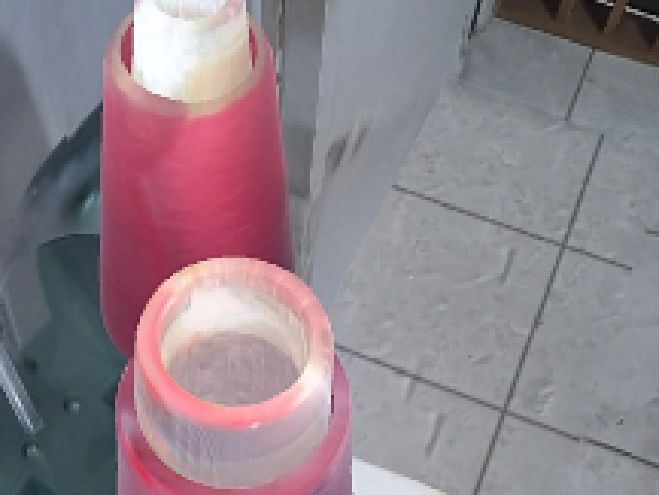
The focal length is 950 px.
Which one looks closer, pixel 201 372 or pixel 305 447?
pixel 305 447

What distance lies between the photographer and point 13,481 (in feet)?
1.154

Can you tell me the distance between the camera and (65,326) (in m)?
0.393

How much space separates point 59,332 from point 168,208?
12.8 cm

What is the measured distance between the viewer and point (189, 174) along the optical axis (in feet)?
0.919

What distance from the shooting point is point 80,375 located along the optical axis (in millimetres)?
380

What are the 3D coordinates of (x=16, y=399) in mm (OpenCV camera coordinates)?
(-116, 56, 337)

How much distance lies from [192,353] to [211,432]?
0.144 ft

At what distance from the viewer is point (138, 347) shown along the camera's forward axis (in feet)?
0.631

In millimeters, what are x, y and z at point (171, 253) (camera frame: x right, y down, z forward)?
(-52, 2, 306)

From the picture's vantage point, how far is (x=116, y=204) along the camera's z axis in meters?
0.304

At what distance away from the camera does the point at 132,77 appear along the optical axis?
275 mm

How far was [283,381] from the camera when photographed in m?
0.236

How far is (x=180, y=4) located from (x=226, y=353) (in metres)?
0.102

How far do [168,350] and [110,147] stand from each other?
0.099 m
